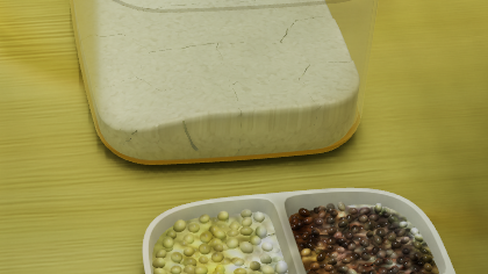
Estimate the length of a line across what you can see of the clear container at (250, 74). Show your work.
Actual size ≈ 16.7 cm
Edges: (79, 59), (370, 59)
Size in the image = 370 - 79 = 291 px
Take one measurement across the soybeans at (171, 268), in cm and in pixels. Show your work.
Actual size ≈ 2.3 cm
Edges: (152, 264), (195, 273)
Size in the image = sqrt((195 - 152)^2 + (273 - 264)^2) = 44 px
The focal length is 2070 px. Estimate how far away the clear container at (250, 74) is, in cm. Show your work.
Depth = focal length * actual size / size in the image = 2070 * 16.7 / 291 = 118.8 cm
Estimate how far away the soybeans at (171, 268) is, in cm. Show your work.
Depth = focal length * actual size / size in the image = 2070 * 2.3 / 44 = 108.2 cm
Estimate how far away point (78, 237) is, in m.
1.132
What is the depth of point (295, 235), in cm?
113.1
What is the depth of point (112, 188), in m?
1.167
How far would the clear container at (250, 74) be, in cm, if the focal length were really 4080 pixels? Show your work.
Depth = focal length * actual size / size in the image = 4080 * 16.7 / 291 = 234.1 cm
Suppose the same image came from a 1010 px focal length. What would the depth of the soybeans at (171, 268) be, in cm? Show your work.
Depth = focal length * actual size / size in the image = 1010 * 2.3 / 44 = 52.8 cm
